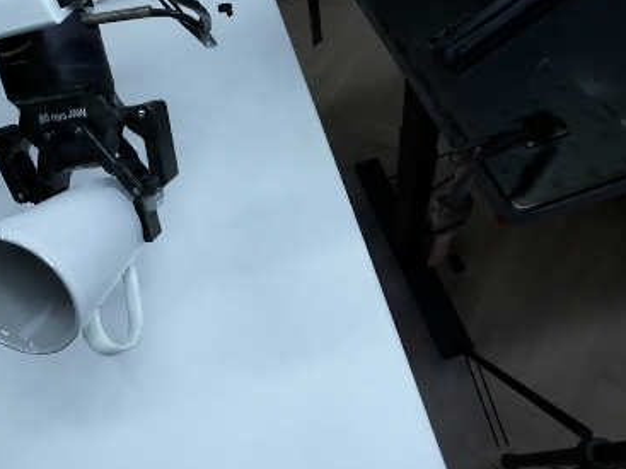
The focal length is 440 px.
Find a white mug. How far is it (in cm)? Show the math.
Pixel: (17, 295)
Endpoints: (44, 354), (47, 199)
Size in the image = sqrt((47 - 44)^2 + (354 - 199)^2) = 155 px
Physical size: about 9.9 cm
Depth = focal length * physical size / size in the image = 440 * 9.9 / 155 = 28.1 cm
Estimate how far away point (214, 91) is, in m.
0.634
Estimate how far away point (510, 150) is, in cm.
40.1
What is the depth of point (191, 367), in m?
0.451
